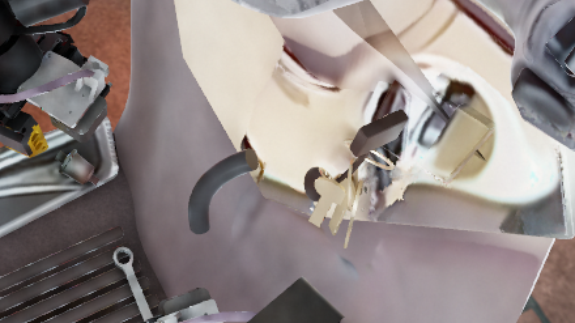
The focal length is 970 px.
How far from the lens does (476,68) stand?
1.601ft

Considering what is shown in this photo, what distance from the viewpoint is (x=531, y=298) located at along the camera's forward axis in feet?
4.748

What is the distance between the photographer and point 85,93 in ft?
2.824

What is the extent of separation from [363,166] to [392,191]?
25 millimetres

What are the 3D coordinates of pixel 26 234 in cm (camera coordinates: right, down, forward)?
(-26.8, 7.7, 98.5)

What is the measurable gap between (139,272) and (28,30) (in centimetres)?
28.8

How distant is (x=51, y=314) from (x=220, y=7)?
42.9 centimetres

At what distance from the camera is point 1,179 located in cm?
99.4

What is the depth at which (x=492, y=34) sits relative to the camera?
1.546 feet

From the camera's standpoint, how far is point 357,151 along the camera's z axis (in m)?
0.507

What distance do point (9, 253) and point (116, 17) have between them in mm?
630

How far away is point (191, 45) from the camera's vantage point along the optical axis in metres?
0.722

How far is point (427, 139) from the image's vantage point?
0.531 m

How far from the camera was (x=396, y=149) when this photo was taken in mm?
553

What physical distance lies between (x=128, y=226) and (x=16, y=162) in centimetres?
13.7

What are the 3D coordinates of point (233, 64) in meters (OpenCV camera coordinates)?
(-0.038, -0.067, 0.679)

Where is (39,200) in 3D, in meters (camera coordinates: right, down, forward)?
(-0.256, 0.042, 0.992)

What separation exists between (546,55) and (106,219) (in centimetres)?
72.0
